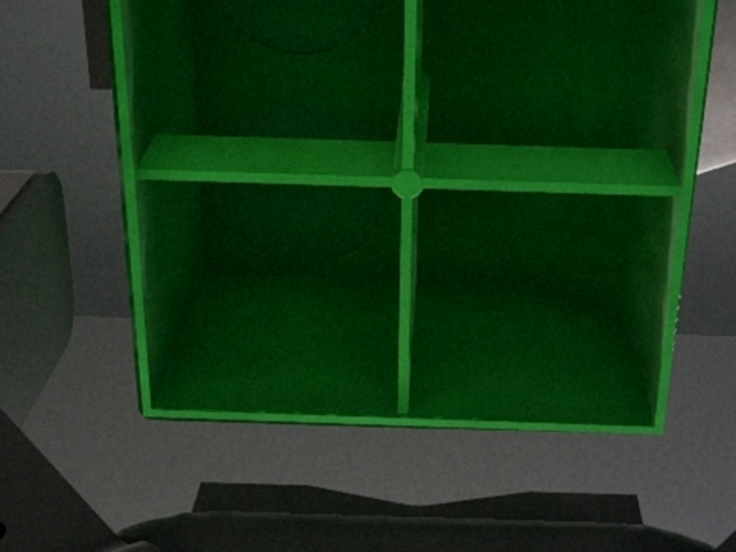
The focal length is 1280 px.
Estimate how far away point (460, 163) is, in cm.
14.6
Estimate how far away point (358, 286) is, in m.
0.183
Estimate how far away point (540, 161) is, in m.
0.147
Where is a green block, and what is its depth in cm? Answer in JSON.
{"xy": [341, 95], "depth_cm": 17.4}
